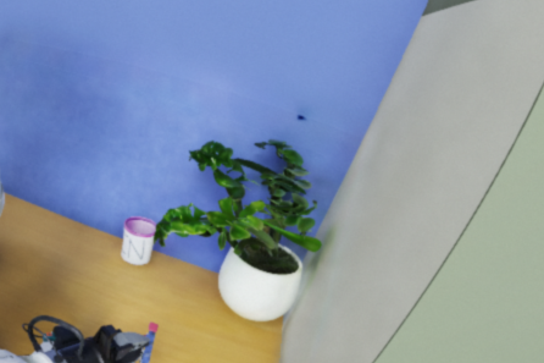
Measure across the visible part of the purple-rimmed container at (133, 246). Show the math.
Actual size ≈ 12.9 cm
Edge pixels: (135, 265), (141, 216)
Apparent size = √((141 − 135)² + (265 − 216)²) = 49 px
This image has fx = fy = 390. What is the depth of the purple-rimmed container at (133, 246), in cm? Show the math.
Distance = focal length × actual size / apparent size = 390 × 12.9 / 49 = 102.7 cm
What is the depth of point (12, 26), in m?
0.817
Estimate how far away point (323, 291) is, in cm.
74.2
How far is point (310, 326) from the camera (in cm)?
73.3
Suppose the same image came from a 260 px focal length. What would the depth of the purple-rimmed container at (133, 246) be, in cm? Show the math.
Distance = focal length × actual size / apparent size = 260 × 12.9 / 49 = 68.4 cm
